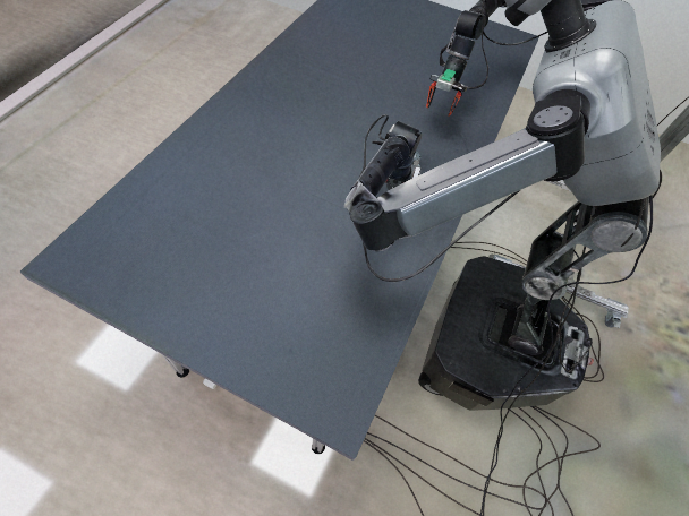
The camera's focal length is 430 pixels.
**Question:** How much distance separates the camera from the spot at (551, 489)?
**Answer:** Approx. 5.5 feet

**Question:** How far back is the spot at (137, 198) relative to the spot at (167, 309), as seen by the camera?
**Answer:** Approx. 0.5 feet

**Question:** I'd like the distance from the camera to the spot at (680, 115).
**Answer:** Approx. 5.3 feet

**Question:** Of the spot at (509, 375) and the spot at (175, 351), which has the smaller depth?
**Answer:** The spot at (175, 351)

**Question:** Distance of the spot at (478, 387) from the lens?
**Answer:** Approx. 5.1 feet

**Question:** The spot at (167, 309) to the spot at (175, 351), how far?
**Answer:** Approx. 0.4 feet

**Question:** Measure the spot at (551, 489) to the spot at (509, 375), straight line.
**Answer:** Approx. 1.7 feet

